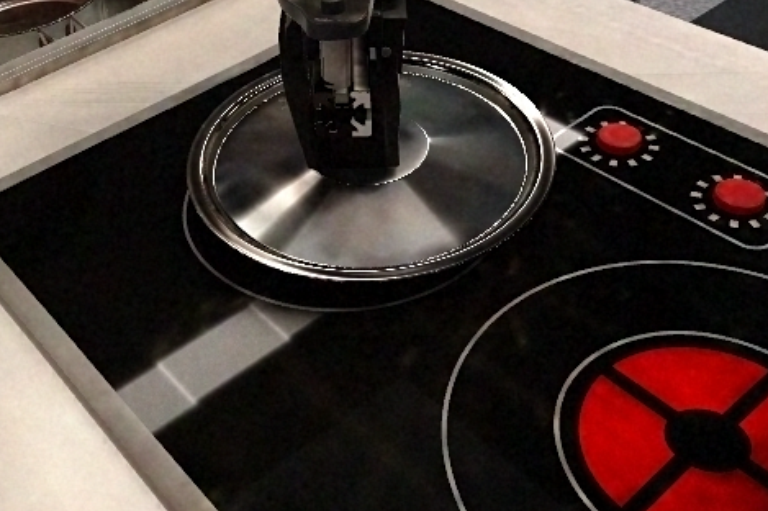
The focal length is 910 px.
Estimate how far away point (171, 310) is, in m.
0.231
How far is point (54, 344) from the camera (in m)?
0.226
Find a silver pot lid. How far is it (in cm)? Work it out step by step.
Location: (302, 225)
Opposite edges: (190, 196), (554, 143)
Size in the image = sqrt((554 - 190)^2 + (196 - 143)^2) = 368 px
True size: about 9.8 cm
Distance from the camera = focal length * true size / size in the image = 910 * 9.8 / 368 = 24.2 cm
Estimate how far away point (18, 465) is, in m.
0.205
